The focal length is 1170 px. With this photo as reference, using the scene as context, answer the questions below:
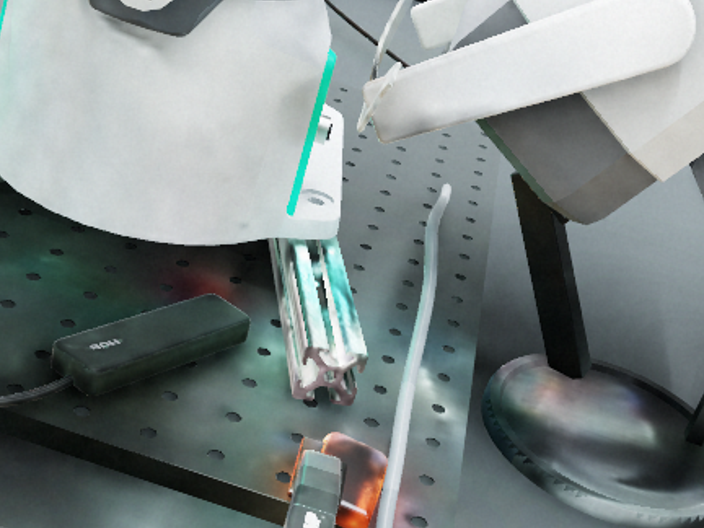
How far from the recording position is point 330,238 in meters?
0.532

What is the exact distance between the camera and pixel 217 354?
18.63 inches

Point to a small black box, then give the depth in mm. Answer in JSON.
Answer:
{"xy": [194, 323], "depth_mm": 464}

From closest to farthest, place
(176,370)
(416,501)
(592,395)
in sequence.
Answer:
(416,501) < (176,370) < (592,395)

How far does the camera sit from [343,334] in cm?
46.1

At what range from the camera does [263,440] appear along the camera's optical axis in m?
0.431

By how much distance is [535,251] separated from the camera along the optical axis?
53.4 centimetres

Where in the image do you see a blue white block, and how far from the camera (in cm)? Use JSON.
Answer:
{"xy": [651, 2], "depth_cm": 40.0}

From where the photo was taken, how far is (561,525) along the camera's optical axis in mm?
454

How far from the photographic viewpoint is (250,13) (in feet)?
1.504

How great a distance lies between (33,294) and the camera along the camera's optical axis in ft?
1.559

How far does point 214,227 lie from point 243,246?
0.073 metres

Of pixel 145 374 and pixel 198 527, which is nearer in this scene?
pixel 198 527

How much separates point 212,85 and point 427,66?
0.092m

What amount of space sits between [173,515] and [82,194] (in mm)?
145

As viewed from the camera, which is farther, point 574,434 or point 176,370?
point 574,434

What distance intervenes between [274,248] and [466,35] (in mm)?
152

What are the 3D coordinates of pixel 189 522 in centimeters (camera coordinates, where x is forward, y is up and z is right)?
(39.8, -8.8, -5.5)

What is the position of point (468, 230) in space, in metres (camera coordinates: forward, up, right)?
(0.651, 0.019, 0.065)
